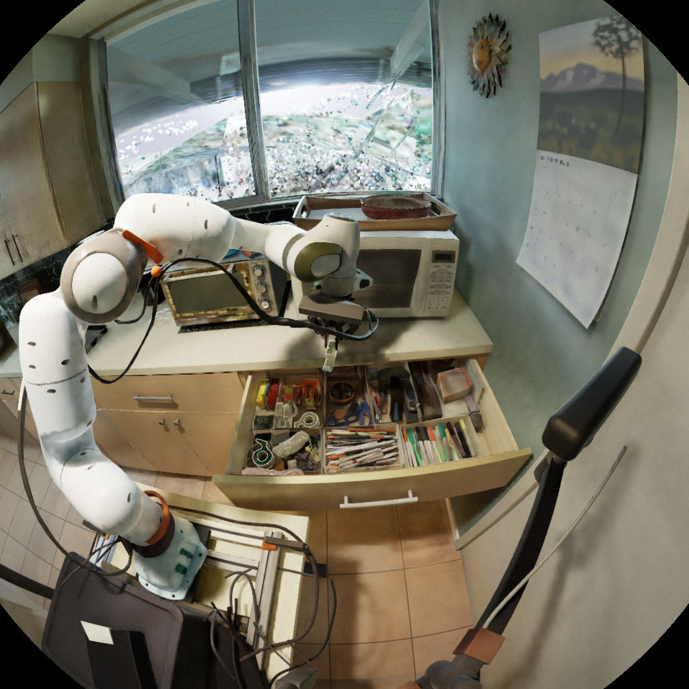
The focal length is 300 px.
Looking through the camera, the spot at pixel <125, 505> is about 11.5 inches away.
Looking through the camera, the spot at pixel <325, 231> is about 21.7 inches away.
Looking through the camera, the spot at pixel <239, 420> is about 31.1 inches away.
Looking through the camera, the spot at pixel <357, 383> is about 42.0 inches away.
